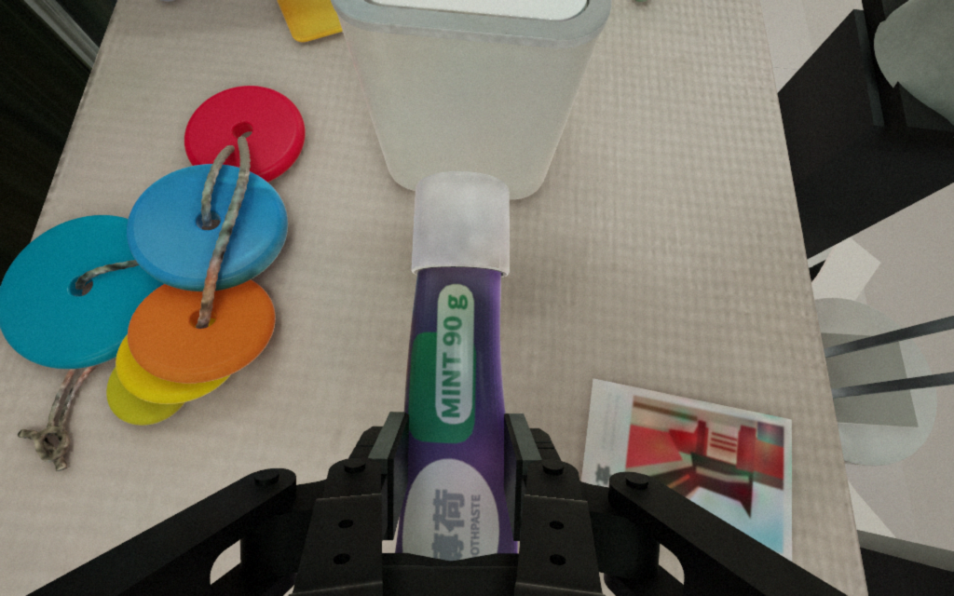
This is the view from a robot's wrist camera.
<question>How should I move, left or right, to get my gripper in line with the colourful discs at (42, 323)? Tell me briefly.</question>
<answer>The colourful discs at (42, 323)? left.</answer>
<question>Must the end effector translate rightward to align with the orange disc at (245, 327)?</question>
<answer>no</answer>
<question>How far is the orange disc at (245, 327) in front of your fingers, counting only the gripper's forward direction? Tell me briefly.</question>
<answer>Looks like 17.0 cm.</answer>
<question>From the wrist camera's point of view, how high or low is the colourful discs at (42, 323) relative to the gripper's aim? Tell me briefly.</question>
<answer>Move 1.2 cm up.</answer>
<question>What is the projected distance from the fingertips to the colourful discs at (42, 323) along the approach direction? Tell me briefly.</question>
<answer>Roughly 18.3 cm ahead of the tips.</answer>
